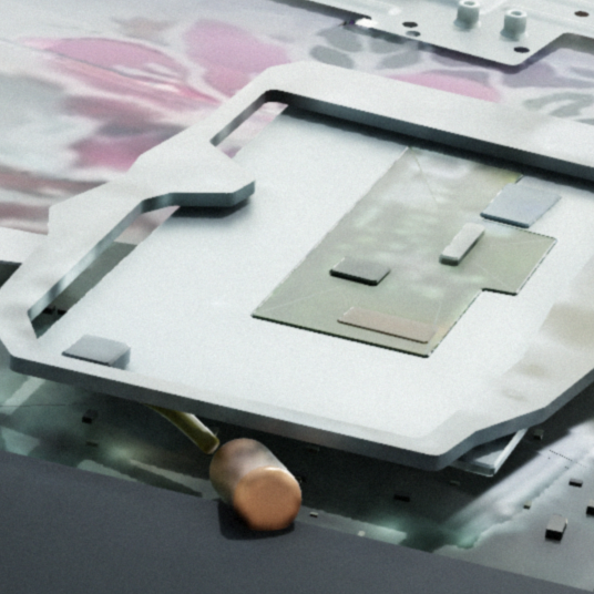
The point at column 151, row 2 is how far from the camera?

Approximately 17.0 in.

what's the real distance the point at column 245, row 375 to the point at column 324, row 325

Approximately 0.7 in.

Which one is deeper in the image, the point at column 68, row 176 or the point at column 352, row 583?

Looks like the point at column 68, row 176.

